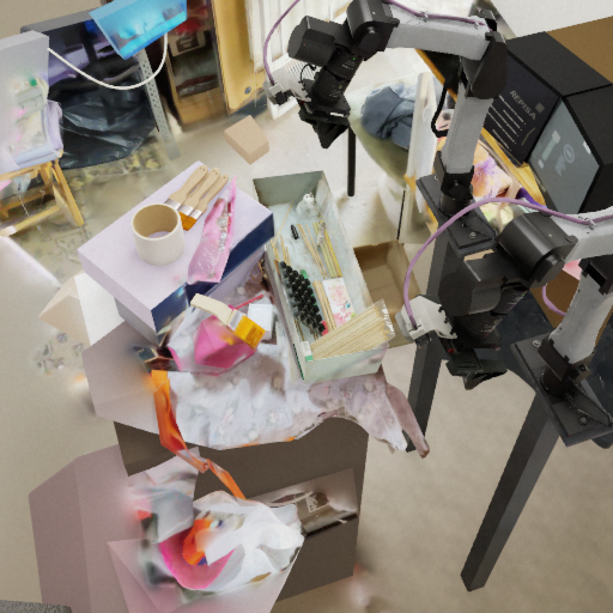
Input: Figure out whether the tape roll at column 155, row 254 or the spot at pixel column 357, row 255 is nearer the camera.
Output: the tape roll at column 155, row 254
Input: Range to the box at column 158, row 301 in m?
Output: 1.52 metres
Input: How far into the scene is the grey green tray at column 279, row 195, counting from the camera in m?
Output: 1.85 metres
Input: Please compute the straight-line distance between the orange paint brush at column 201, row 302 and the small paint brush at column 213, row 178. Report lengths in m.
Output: 0.27 metres
